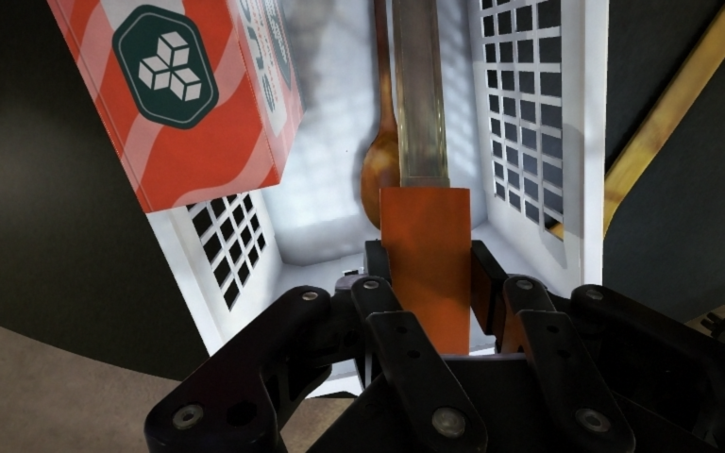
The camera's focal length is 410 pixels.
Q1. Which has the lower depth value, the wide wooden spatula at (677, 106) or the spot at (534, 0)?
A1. spot at (534, 0)

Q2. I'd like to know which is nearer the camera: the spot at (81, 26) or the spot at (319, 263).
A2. spot at (81, 26)

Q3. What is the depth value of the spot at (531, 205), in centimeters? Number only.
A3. 30.1

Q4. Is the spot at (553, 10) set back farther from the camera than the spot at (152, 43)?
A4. yes

